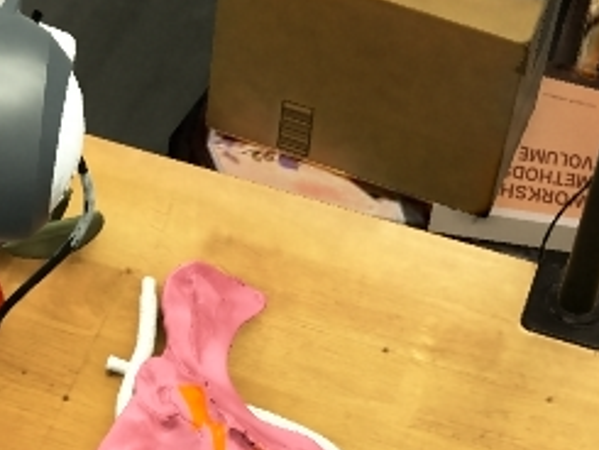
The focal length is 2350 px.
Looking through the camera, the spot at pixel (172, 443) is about 1.8 m away.
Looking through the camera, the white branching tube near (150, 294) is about 1.9 m away.
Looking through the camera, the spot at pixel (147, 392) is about 1.8 m away.
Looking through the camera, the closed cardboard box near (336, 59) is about 2.5 m away.
